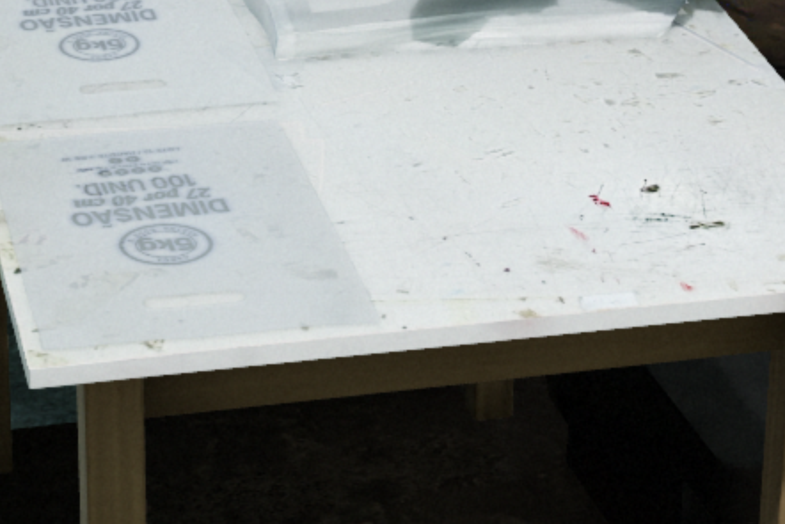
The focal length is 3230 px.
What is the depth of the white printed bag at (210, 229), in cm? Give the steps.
True size ~ 27.7 cm
Edge pixels: (12, 246), (329, 220)
Size in the image = sqrt((329 - 12)**2 + (246 - 220)**2) = 318 px
Depth = focal length * true size / size in the image = 3230 * 27.7 / 318 = 281.4 cm
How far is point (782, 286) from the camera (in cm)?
273.4
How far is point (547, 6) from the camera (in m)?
3.221
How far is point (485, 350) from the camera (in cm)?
276.4
